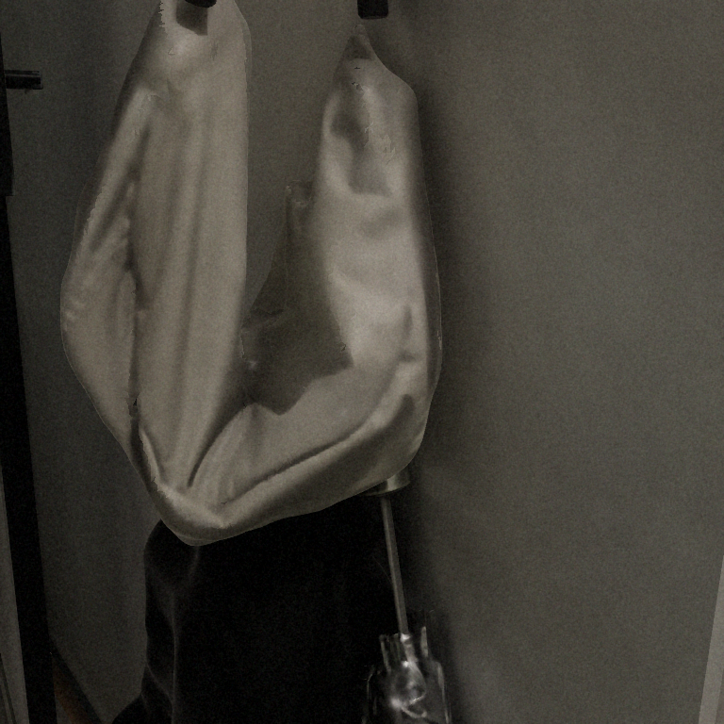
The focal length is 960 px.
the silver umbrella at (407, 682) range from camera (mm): 598
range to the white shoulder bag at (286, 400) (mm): 522
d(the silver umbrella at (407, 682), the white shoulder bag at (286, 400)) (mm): 208
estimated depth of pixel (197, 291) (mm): 524
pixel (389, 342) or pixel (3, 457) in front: pixel (389, 342)
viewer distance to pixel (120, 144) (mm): 494
